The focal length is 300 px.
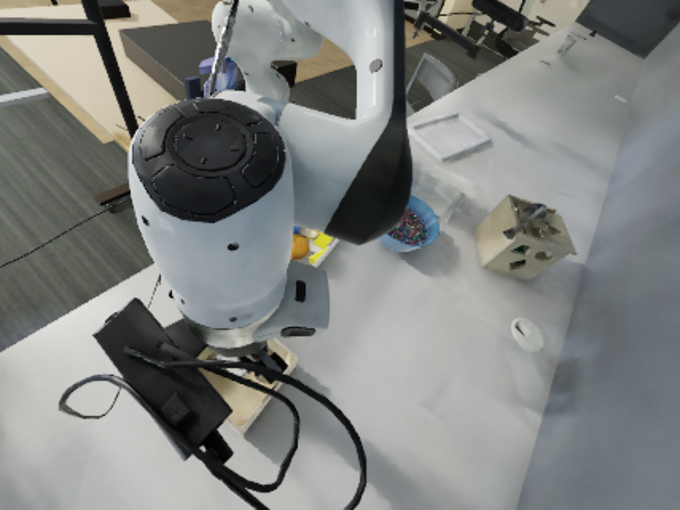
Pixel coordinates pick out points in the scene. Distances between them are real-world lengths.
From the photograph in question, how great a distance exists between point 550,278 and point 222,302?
0.924 meters

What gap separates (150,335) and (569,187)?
140.6cm

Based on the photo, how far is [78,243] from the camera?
1.653 m

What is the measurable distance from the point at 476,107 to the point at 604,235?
0.760m

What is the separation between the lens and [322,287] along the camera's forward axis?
0.283 meters

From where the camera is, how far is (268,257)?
167mm

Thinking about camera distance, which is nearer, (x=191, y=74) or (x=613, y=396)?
(x=613, y=396)

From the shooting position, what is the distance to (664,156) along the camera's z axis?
3.166ft

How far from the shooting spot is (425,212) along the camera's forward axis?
779mm

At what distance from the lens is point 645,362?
0.485 meters

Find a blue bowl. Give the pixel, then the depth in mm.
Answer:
[425,212], 779 mm

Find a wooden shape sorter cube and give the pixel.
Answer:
(499, 257)

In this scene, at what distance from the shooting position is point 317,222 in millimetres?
236

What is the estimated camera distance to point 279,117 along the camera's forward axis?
0.214 meters

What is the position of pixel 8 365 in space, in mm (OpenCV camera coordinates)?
(-491, 165, 445)

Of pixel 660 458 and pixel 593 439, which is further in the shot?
pixel 593 439

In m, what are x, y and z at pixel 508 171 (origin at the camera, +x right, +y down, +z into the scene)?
(0.625, -0.308, 1.099)

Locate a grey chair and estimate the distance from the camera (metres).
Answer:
(433, 69), 1.487 metres

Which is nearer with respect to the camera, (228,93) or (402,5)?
(228,93)

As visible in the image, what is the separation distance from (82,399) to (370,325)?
1.585ft
